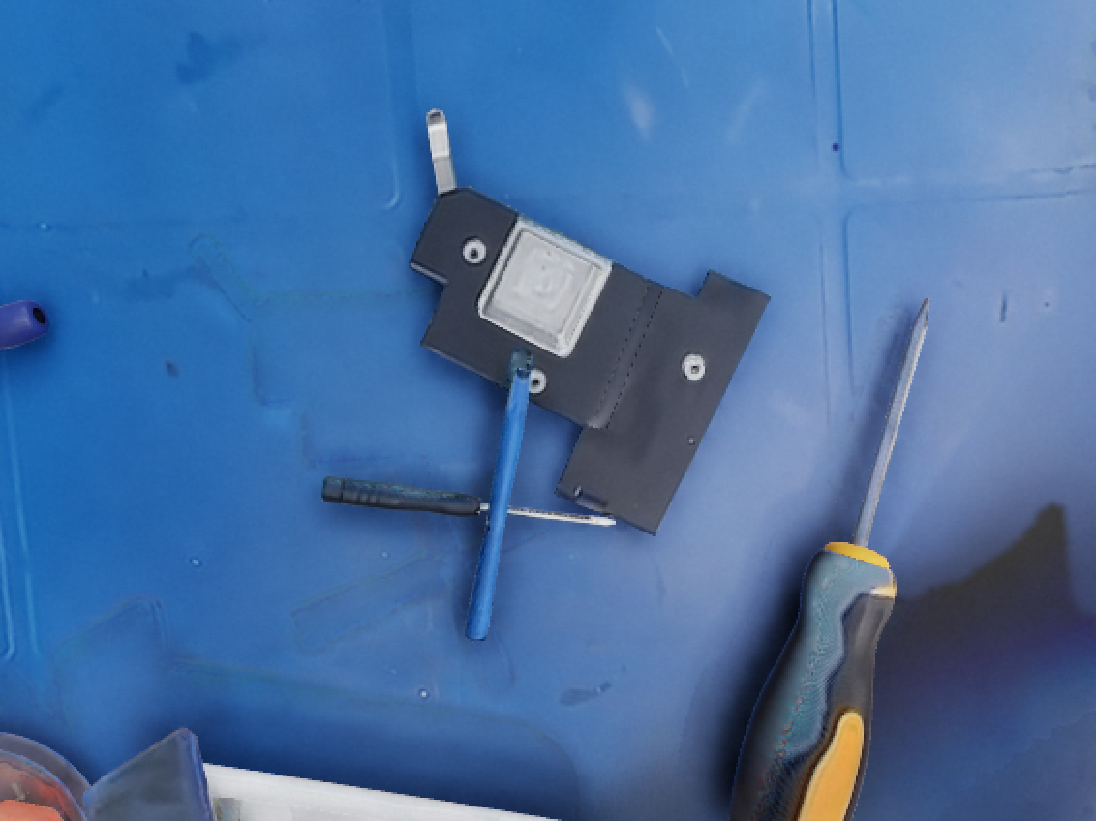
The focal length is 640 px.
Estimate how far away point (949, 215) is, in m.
0.180
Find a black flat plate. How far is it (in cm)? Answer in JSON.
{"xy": [653, 401], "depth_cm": 17.6}
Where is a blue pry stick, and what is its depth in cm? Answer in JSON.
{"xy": [481, 607], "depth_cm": 17.2}
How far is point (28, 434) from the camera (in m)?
0.176
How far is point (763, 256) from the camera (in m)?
0.179
